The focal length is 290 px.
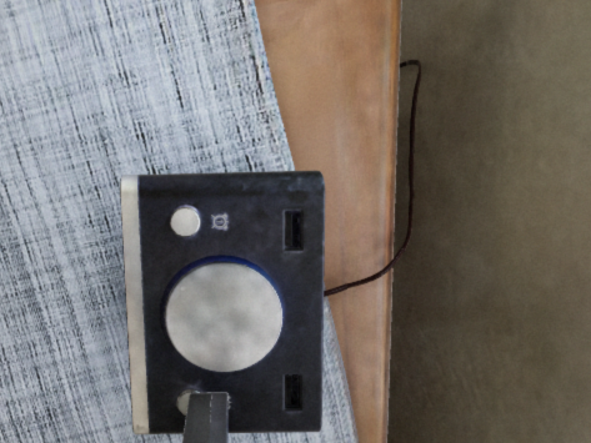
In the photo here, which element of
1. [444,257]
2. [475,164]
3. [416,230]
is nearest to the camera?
[475,164]

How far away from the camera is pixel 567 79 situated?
0.190m

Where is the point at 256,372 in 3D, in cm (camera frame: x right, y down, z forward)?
(-1.6, 5.3, 10.3)

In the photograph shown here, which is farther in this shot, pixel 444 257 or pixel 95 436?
pixel 444 257

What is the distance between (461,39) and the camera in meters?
0.254

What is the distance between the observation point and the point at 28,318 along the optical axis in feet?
0.446

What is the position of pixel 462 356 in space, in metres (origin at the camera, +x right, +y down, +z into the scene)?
(0.114, 0.101, 0.259)

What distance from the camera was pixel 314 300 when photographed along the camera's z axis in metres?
0.106

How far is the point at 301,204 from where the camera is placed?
101mm

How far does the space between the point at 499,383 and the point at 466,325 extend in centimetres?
3.8

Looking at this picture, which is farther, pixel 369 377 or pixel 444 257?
pixel 444 257

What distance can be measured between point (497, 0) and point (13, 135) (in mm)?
307

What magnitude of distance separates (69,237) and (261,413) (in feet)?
0.432

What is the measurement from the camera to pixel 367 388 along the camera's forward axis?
0.191 m

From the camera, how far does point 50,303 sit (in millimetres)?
138

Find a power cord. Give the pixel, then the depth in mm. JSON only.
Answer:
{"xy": [411, 124], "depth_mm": 219}

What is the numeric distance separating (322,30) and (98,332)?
209 mm

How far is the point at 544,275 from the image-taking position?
7.99 inches
